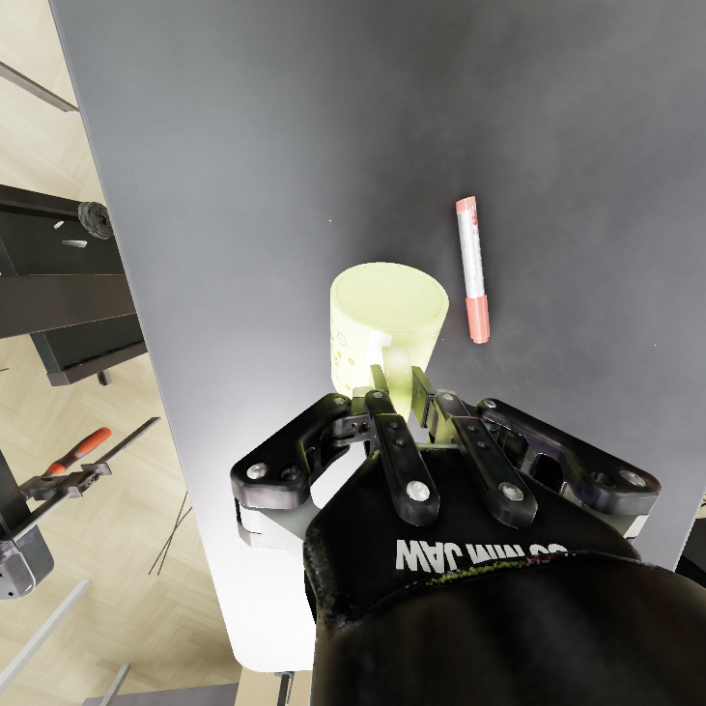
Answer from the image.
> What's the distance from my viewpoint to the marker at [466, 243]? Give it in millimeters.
243 mm
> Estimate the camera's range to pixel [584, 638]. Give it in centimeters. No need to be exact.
3 cm
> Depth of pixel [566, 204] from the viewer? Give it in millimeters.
249 mm
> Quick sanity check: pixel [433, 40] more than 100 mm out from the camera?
yes
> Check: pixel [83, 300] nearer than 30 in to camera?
yes
